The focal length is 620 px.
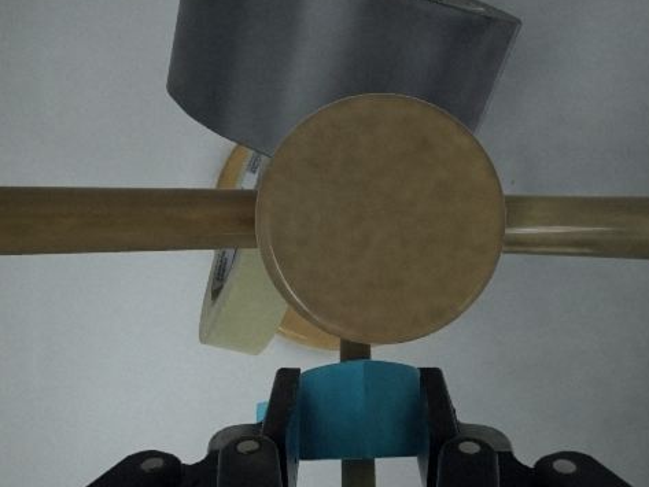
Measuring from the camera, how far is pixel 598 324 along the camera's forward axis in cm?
40.1

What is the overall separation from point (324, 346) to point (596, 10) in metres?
0.281

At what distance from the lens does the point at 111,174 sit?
40.5 cm

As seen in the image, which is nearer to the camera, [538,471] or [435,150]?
[435,150]

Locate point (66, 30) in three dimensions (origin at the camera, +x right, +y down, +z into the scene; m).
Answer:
(-0.163, -0.135, 0.403)

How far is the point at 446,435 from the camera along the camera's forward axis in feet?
0.452

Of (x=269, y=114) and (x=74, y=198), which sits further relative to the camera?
(x=269, y=114)

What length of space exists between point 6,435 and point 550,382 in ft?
1.157

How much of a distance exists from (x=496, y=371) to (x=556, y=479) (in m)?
0.296

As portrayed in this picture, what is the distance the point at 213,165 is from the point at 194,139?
0.81 inches

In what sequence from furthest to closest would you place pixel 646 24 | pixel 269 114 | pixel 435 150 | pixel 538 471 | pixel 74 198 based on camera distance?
pixel 646 24, pixel 269 114, pixel 538 471, pixel 74 198, pixel 435 150

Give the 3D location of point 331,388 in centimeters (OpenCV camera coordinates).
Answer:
(0.2, 3.5, 14.9)

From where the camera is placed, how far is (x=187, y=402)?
1.338 ft

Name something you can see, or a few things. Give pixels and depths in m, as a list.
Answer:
- wooden mug stand (382, 188): 0.055 m
- blue clamp (336, 410): 0.146 m

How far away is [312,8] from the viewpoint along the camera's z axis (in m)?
0.147

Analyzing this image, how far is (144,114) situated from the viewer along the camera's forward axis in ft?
1.323

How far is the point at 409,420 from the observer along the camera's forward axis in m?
0.150

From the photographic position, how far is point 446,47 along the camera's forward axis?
0.154 metres
